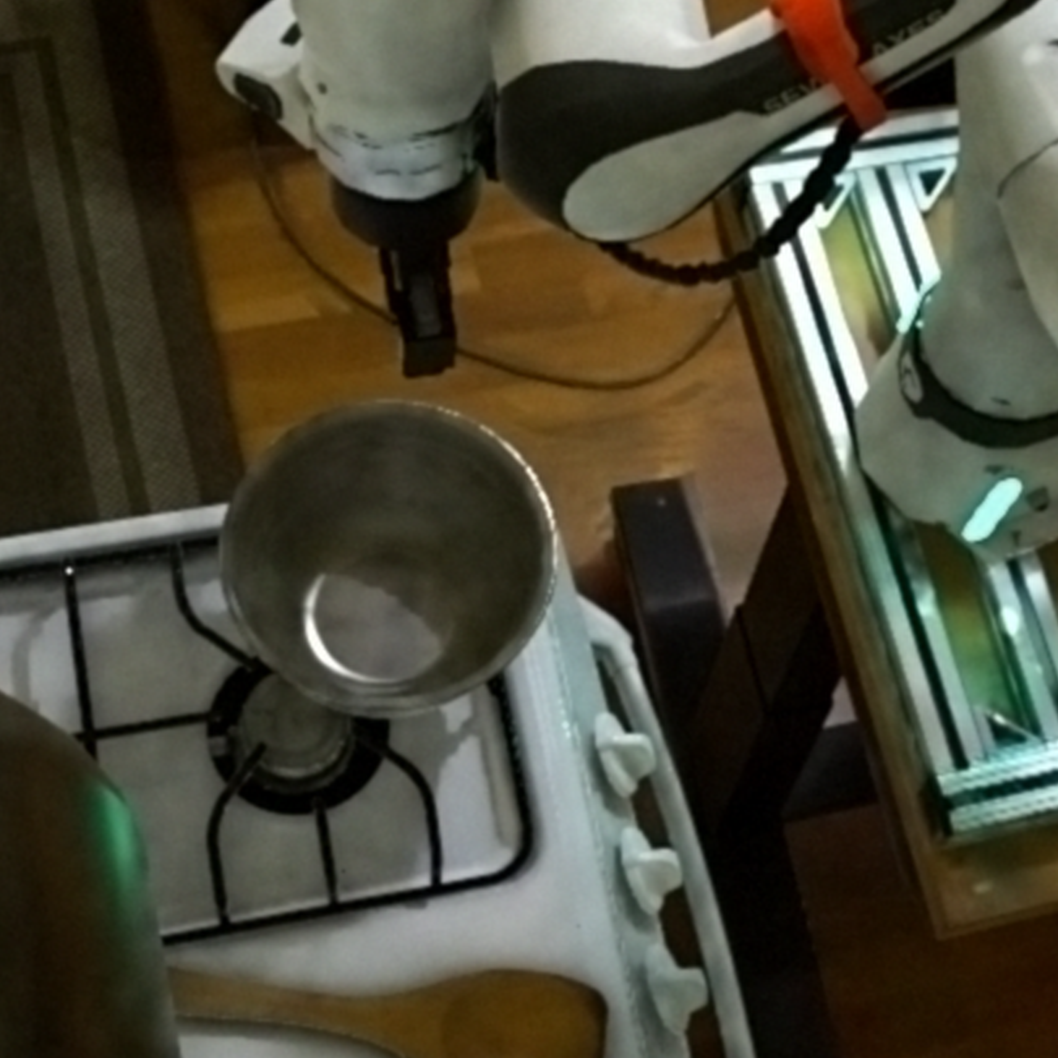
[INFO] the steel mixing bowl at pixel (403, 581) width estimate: 18cm
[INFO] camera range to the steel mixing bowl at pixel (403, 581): 141cm
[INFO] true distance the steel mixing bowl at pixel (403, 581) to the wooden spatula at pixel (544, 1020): 26cm
